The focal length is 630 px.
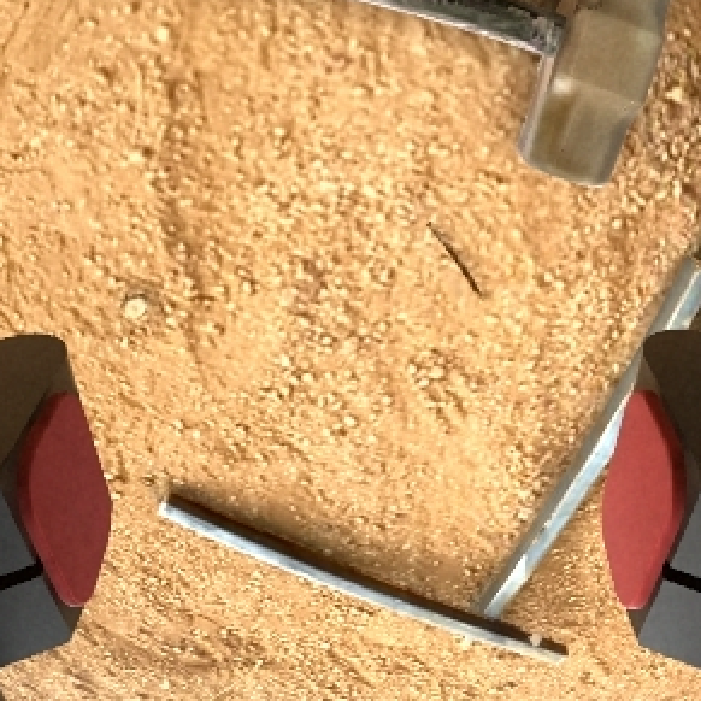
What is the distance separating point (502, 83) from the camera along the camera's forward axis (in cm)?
21.5

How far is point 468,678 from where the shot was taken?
38.8 centimetres

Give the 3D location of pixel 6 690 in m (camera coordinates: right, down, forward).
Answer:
(-0.301, 0.290, 0.438)

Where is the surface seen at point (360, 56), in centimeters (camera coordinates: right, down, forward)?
(0.3, -10.7, 21.4)

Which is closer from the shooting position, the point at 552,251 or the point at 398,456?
the point at 552,251

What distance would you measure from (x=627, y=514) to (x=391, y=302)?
0.171 meters

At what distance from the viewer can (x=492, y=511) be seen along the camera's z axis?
31.2cm

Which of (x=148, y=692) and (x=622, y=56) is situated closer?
(x=622, y=56)

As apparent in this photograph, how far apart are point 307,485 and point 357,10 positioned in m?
0.217

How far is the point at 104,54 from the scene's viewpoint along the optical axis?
0.216 metres

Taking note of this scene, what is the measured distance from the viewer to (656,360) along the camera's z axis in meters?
0.102

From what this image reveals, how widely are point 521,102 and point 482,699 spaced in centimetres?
39.1

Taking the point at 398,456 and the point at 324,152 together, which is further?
the point at 398,456

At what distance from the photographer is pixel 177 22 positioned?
0.690ft

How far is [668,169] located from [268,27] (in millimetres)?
163

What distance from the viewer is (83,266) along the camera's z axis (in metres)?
0.260

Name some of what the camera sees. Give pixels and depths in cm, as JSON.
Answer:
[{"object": "hammer", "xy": [562, 119], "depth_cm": 18.8}]

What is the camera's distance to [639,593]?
8.9 centimetres
